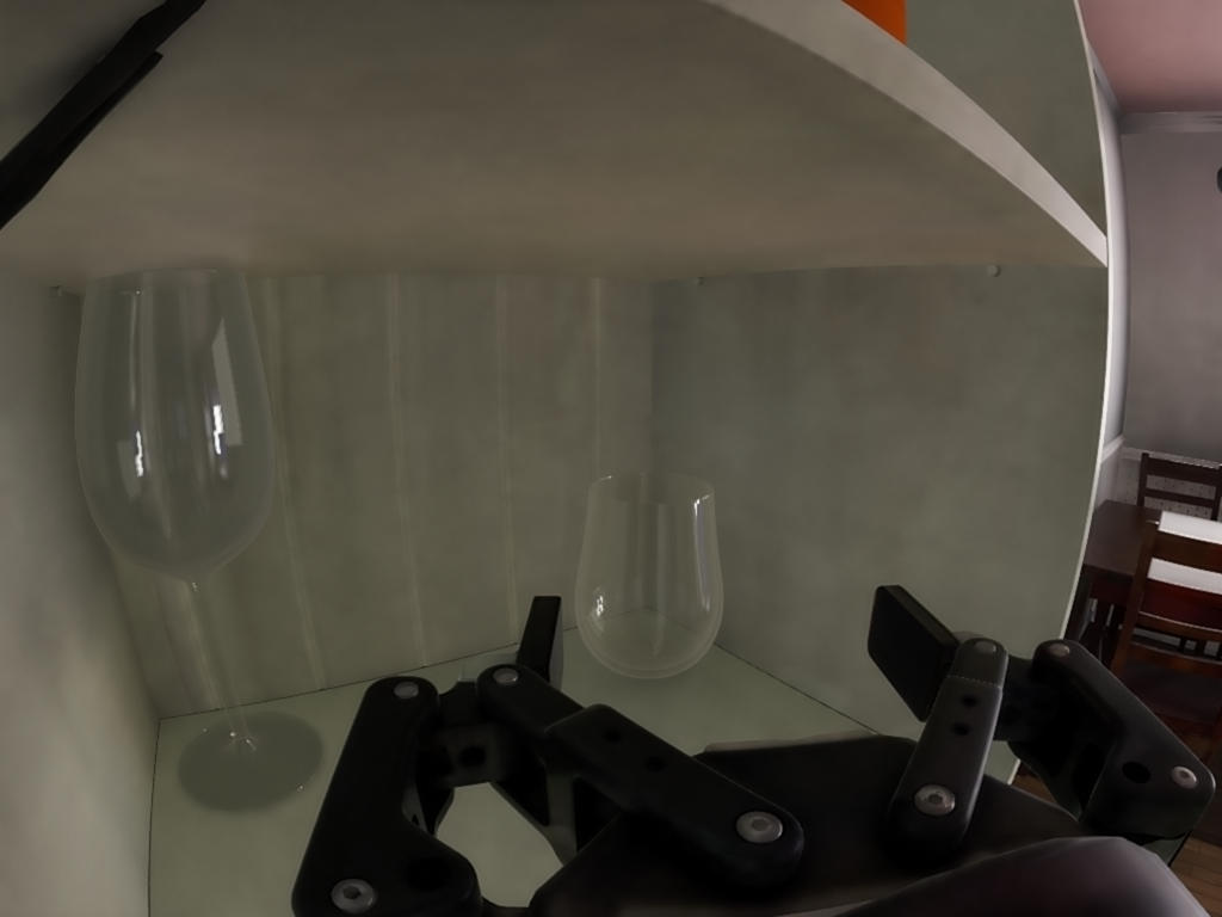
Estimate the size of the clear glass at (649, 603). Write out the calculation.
Actual size ≈ 12.6 cm
Edges: (649, 471), (649, 677)
Apparent size = 677 - 471 = 206 px
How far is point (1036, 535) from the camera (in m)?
0.201
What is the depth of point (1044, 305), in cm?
18.8
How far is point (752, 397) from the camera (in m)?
0.332
